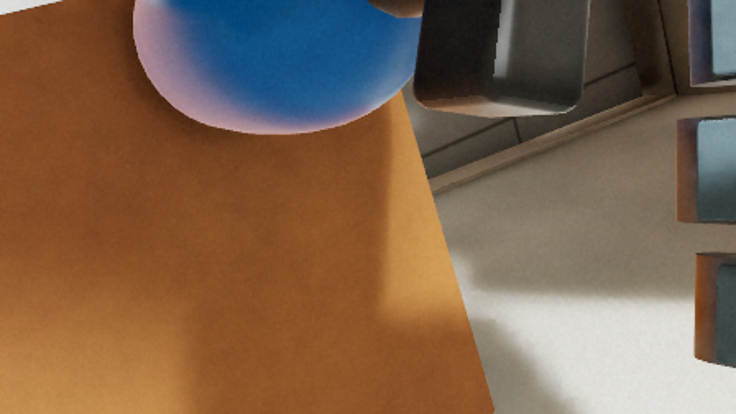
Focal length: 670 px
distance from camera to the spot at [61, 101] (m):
0.250
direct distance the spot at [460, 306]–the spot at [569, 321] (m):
0.165
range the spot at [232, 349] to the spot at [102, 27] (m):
0.139
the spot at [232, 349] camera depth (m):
0.288
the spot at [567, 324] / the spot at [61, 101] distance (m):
0.355
